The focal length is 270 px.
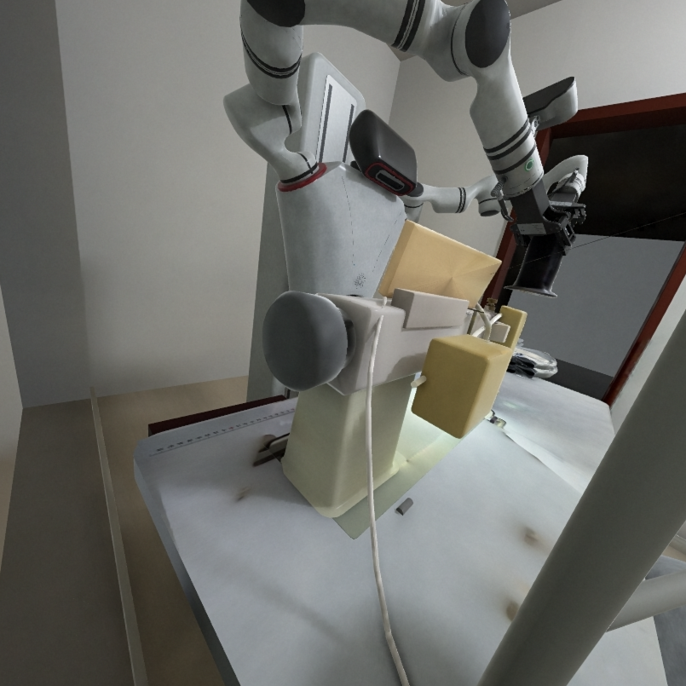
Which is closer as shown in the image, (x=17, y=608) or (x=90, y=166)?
(x=17, y=608)

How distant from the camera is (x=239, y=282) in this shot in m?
2.060

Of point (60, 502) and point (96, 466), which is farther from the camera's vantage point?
point (96, 466)

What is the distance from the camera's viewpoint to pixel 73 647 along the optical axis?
0.740m

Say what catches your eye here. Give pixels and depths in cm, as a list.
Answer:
- handwheel (297, 320): 20.4 cm
- black thread cone (543, 275): 44.0 cm

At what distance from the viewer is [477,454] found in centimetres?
40.6

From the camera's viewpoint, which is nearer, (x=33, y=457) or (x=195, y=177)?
(x=33, y=457)

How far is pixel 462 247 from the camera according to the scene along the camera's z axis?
0.925 ft

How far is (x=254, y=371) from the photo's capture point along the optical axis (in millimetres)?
903

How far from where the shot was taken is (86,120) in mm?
1408

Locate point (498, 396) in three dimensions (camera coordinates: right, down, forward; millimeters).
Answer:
(432, 149, 663)

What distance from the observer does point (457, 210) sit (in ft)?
2.620

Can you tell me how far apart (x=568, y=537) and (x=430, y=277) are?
0.260 m

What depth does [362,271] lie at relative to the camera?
2.199 ft

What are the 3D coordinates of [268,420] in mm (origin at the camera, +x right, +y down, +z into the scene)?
(-103, 121, 418)

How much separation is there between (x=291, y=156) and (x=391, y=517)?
1.971 feet

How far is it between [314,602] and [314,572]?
0.071 feet

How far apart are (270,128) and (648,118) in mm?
2061
